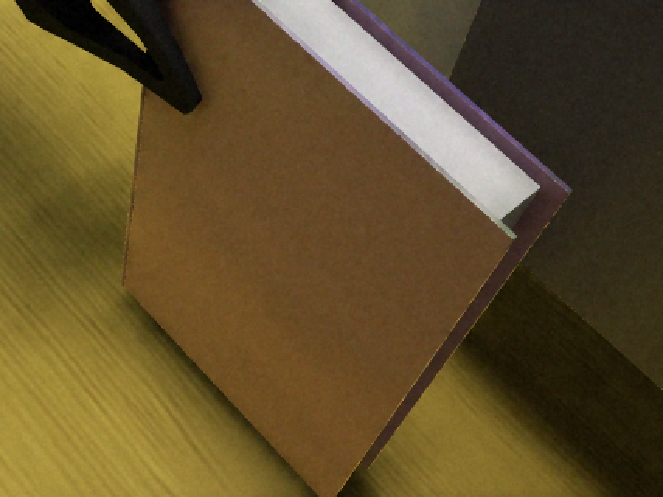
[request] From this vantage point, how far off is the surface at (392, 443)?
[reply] Close to 51.8 cm.
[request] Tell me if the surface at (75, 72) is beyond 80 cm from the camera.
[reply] no
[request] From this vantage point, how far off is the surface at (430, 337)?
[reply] It's about 34.3 cm away.
